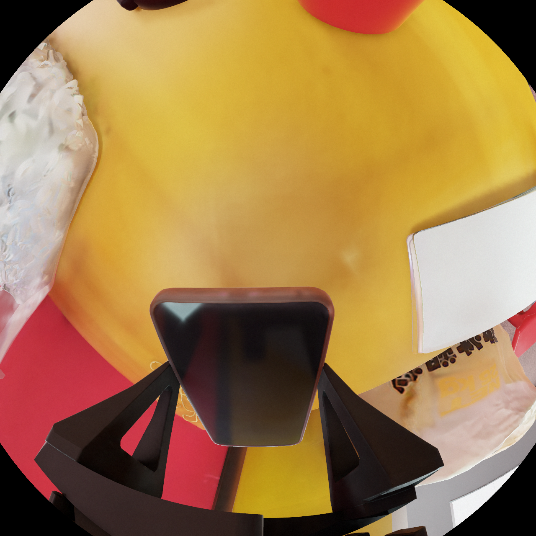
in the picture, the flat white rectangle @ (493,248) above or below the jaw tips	Above.
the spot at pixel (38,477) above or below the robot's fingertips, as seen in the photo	Below.
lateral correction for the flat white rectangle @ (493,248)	Right.
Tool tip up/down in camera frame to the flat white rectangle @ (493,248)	Up.
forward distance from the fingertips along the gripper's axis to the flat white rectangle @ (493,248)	2 centimetres.
